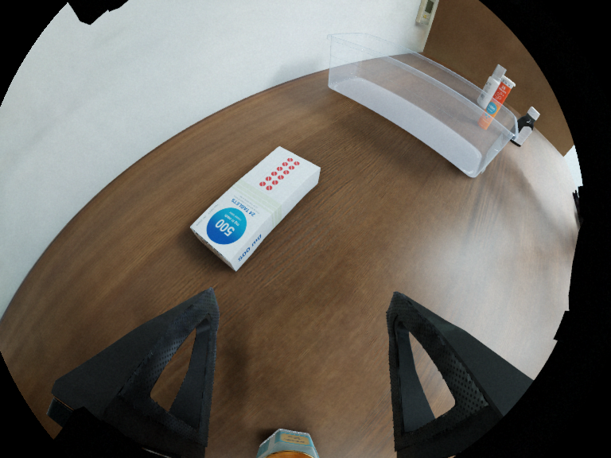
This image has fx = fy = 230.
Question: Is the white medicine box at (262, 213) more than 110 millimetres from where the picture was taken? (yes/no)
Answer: yes

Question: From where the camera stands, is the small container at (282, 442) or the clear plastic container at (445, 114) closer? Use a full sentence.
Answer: Between the clear plastic container at (445, 114) and the small container at (282, 442), the nearer to the camera turns out to be the small container.

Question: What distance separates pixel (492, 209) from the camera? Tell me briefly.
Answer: The picture puts pixel (492, 209) at a depth of 242 millimetres.

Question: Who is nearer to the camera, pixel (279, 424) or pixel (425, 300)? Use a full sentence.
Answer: Of pixel (279, 424) and pixel (425, 300), the shallower in depth is pixel (279, 424).

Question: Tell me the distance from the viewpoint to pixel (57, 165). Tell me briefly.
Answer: Pixel (57, 165) sits 138 millimetres from the camera.

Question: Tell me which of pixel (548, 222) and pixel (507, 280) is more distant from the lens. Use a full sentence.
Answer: From the camera's viewpoint, the farther of pixel (548, 222) and pixel (507, 280) is pixel (548, 222).

